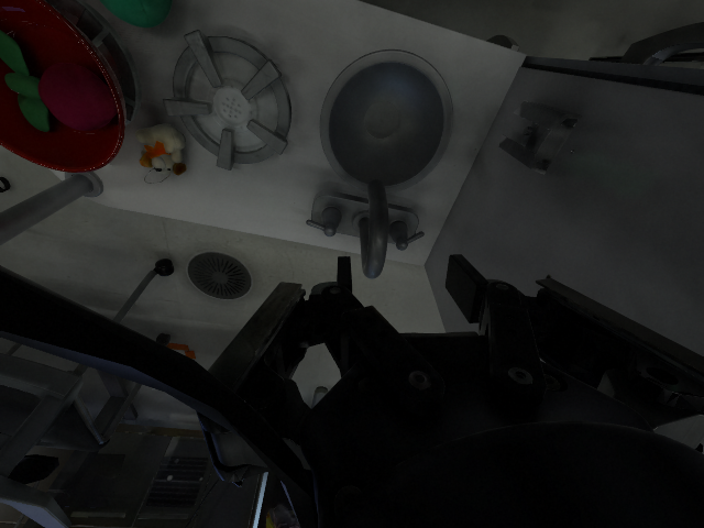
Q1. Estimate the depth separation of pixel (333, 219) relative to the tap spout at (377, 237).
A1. Around 11.8 cm, I think.

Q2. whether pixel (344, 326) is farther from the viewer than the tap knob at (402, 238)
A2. nope

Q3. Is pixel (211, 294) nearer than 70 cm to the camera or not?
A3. nope

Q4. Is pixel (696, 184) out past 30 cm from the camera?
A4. nope

